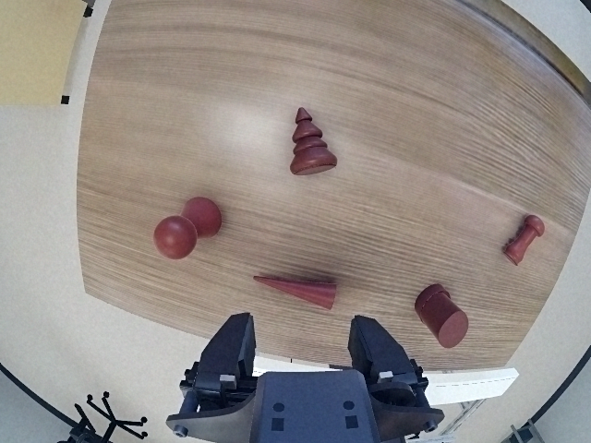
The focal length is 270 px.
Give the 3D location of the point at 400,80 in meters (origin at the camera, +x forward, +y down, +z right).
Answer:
(0.187, -0.117, 0.087)

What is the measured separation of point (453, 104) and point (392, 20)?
0.298 ft

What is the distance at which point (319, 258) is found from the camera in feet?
0.77

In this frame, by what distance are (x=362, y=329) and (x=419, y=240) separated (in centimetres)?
14.4

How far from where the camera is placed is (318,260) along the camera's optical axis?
23.5cm

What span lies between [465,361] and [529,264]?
157 mm

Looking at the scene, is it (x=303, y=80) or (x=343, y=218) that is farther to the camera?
(x=343, y=218)

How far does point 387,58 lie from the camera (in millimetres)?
181

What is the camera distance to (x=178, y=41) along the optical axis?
0.18m

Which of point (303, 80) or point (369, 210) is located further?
point (369, 210)

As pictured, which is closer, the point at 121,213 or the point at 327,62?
the point at 327,62

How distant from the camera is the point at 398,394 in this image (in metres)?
0.07

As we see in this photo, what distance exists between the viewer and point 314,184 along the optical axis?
0.21 m

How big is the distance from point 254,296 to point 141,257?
0.12 meters

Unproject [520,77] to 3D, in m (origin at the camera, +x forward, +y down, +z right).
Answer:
(0.174, -0.148, 0.231)

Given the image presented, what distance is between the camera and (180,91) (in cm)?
19.2

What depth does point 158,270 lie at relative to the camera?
24.3 cm
